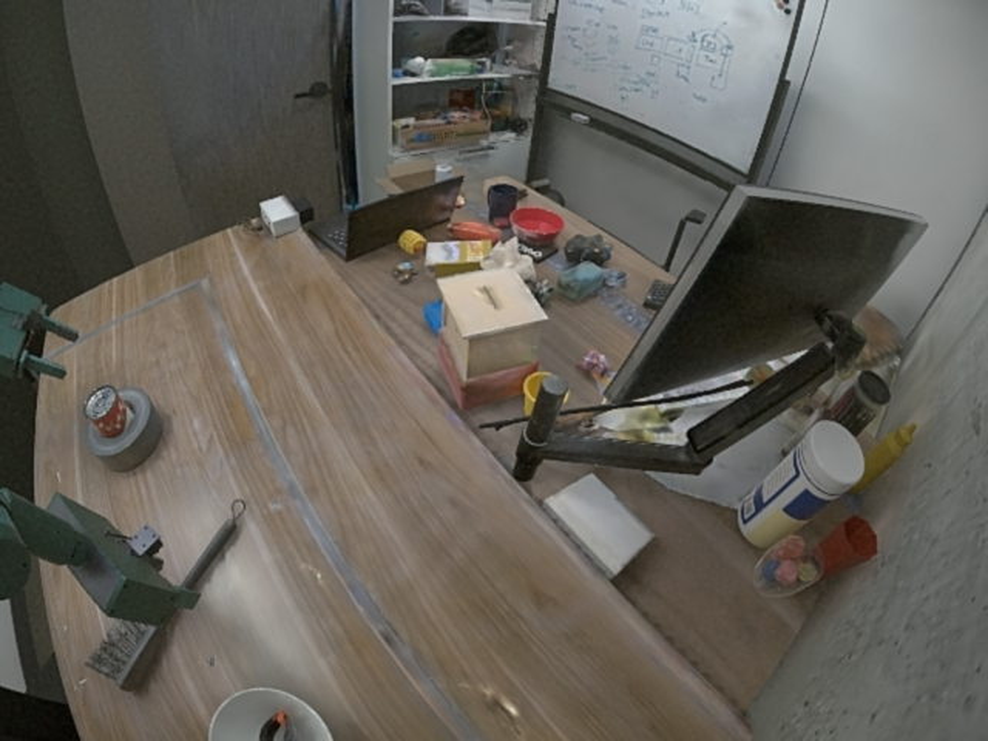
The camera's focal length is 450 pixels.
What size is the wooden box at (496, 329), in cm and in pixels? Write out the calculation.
Physical span: about 17.7 cm
Opposite edges: (483, 270), (506, 370)
Span in pixels = sqrt((506 - 483)^2 + (370 - 270)^2) = 103 px
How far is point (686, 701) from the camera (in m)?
0.407
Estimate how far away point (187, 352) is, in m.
0.714
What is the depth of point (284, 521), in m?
0.533
